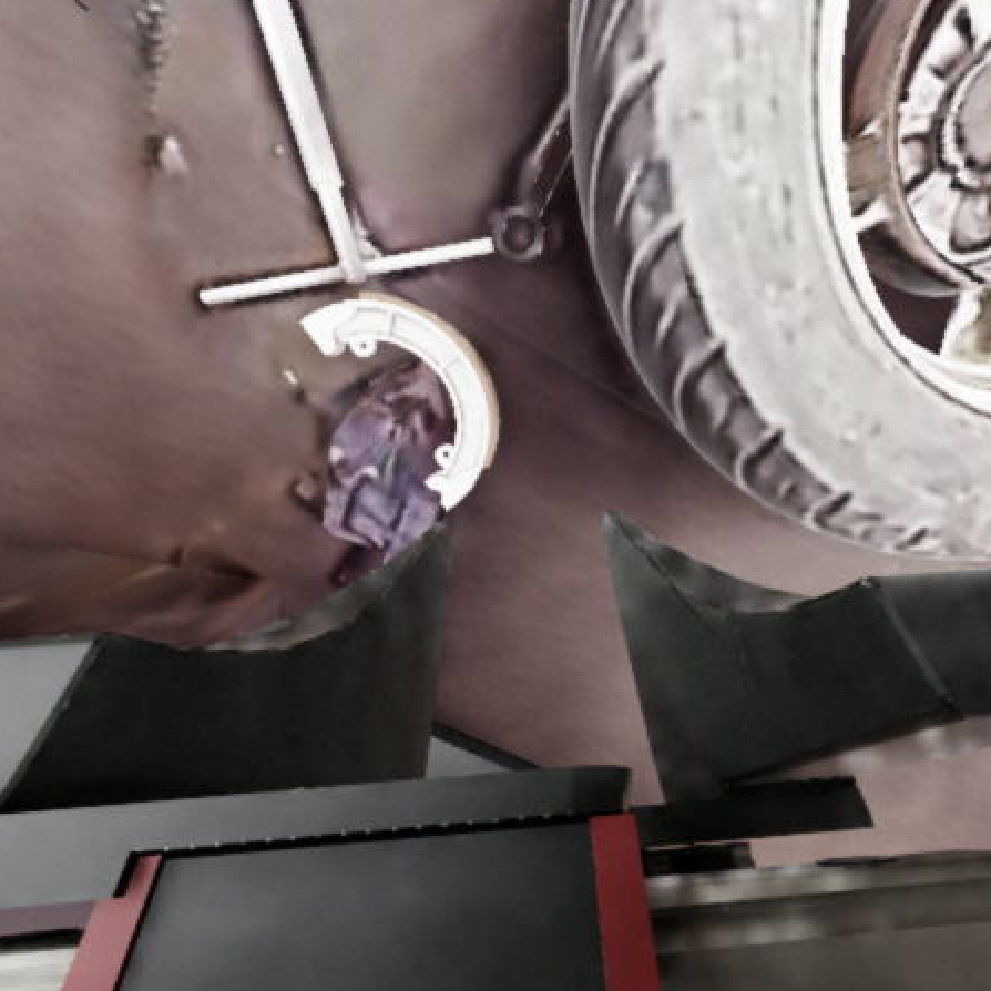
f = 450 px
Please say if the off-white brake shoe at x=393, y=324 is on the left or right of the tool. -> left
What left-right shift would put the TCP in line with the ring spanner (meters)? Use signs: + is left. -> -0.017
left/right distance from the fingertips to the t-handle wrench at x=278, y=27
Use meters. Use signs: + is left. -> 0.099
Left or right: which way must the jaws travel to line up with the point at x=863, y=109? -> right
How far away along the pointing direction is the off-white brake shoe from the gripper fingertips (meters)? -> 0.132
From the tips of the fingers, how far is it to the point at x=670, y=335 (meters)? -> 0.082
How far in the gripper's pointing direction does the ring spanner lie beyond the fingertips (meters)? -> 0.175
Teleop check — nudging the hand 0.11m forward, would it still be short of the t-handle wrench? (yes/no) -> Yes
